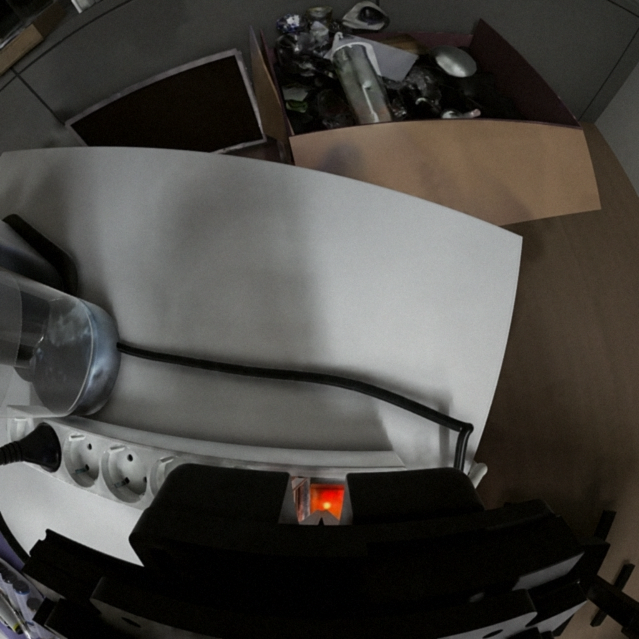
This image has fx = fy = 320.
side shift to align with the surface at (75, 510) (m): left: 0.222
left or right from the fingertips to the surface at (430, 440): right
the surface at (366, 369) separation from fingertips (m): 0.096
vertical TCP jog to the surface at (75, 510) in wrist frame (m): down: 0.090
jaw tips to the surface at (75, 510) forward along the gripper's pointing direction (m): 0.030
